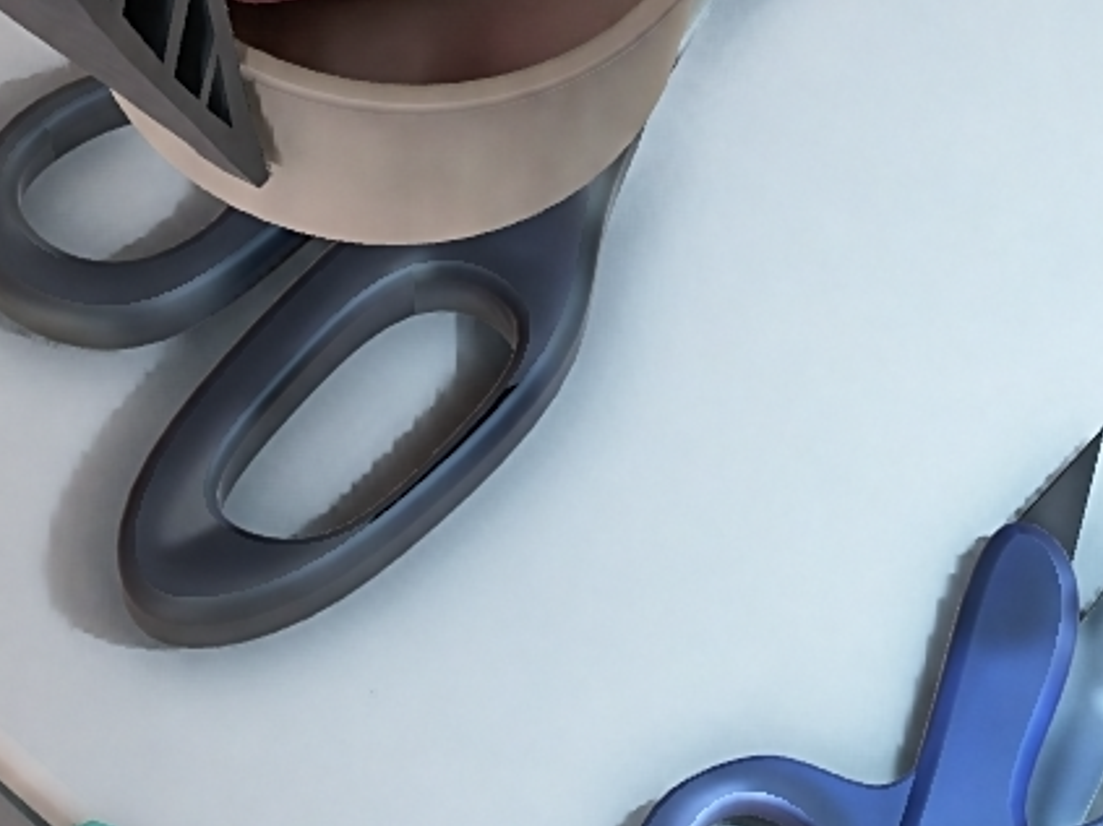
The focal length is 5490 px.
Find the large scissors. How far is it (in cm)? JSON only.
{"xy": [241, 579], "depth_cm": 71.7}
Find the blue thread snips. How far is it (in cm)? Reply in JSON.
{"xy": [1010, 676], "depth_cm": 71.5}
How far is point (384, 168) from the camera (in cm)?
49.5
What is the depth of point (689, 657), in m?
0.728
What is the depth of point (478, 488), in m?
0.739
